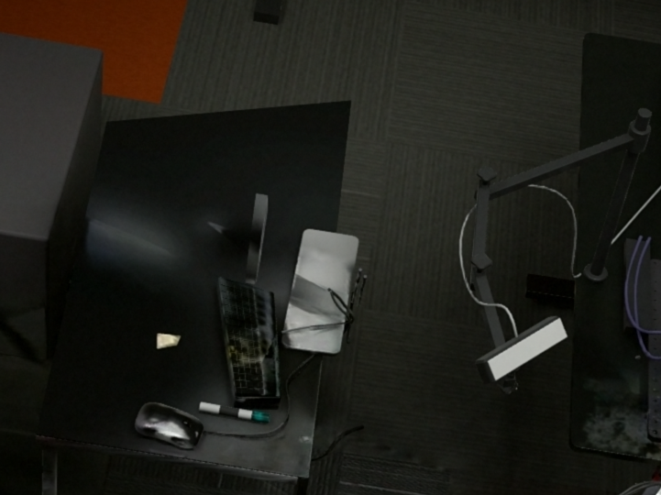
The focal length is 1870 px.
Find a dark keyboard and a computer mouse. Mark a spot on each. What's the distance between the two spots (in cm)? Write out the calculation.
Dark keyboard: at (244, 350), depth ≈ 338.6 cm
Computer mouse: at (159, 419), depth ≈ 324.4 cm
Gap across the image ≈ 17.6 cm
Depth gap = 338.6 - 324.4 = 14.2 cm
Total distance = sqrt(gap across the image^2 + depth gap^2) = sqrt(17.6^2 + 14.2^2) = 22.6 cm
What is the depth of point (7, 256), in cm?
403.5
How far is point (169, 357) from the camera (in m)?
3.390
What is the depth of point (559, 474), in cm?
432.6
